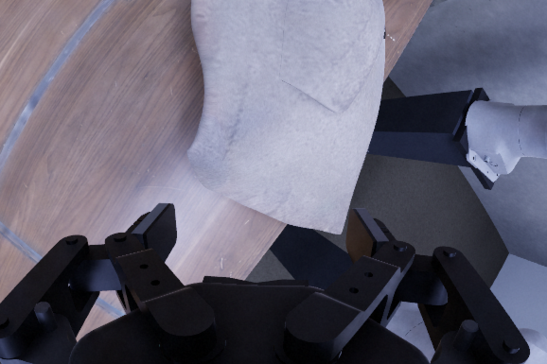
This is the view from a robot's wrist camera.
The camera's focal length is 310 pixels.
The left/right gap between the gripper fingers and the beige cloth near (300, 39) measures 4.0 centimeters to the right.
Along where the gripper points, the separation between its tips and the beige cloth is 24.3 centimeters.
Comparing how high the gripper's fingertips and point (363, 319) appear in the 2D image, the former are higher.
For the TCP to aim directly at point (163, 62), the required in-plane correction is 16.1 centimeters to the left and 11.0 centimeters up.
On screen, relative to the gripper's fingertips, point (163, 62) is higher.
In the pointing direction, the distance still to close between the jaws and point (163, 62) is 31.9 centimeters.
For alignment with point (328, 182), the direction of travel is right.
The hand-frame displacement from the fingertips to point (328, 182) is 9.6 centimeters to the right, 7.5 centimeters down and 31.3 centimeters forward.
